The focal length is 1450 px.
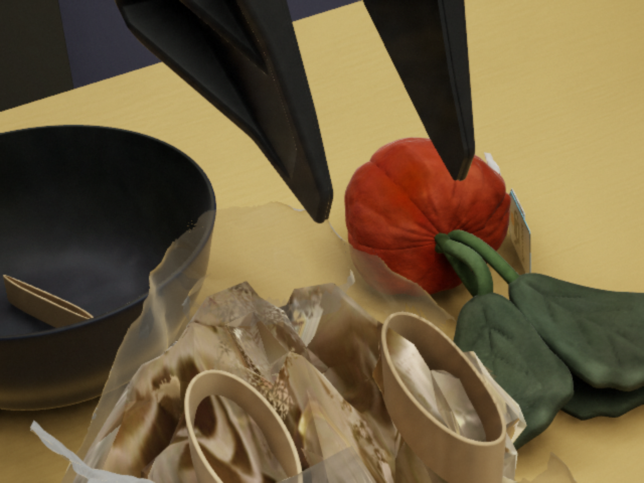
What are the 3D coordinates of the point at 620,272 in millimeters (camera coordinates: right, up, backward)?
(149, -15, -724)

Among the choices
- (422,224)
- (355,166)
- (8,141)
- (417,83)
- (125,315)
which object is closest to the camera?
(417,83)

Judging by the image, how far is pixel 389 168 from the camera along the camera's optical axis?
69.5cm

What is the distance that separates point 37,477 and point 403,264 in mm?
196

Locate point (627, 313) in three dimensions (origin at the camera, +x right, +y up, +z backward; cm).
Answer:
(13.7, -3.2, -64.9)

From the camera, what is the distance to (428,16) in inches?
13.27

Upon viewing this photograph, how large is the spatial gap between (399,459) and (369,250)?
33.9 cm

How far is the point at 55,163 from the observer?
0.74 meters

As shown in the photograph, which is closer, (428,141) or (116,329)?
(116,329)

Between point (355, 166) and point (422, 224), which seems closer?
point (422, 224)

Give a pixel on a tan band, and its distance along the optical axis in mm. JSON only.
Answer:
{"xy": [436, 352], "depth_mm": 363}

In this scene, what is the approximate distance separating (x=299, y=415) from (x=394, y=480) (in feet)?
0.10

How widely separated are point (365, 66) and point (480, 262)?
27.1 cm

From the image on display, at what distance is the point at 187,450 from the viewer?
0.35 m

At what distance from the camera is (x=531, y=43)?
3.015 ft

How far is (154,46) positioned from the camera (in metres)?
0.35

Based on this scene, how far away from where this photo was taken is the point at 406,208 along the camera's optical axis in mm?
684

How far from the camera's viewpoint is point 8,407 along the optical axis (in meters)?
0.65
